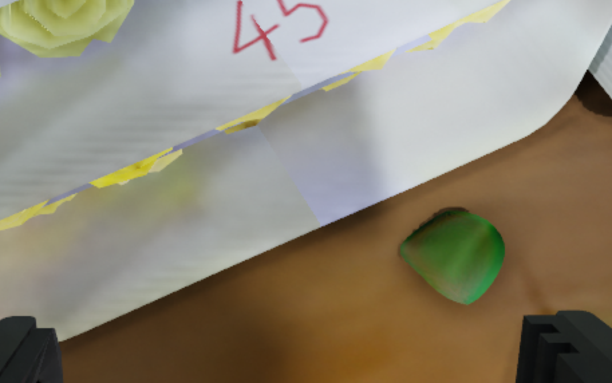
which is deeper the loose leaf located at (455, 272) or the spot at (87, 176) The loose leaf located at (455, 272) is more distant.
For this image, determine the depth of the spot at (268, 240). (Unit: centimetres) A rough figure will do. Its depth is about 21cm.
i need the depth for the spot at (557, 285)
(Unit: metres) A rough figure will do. Approximately 0.22m.
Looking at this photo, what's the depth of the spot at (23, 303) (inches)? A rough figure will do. The camera is 8in from the spot at (23, 303).
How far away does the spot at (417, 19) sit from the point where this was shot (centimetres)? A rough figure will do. Around 15cm.
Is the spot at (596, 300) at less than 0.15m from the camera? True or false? false
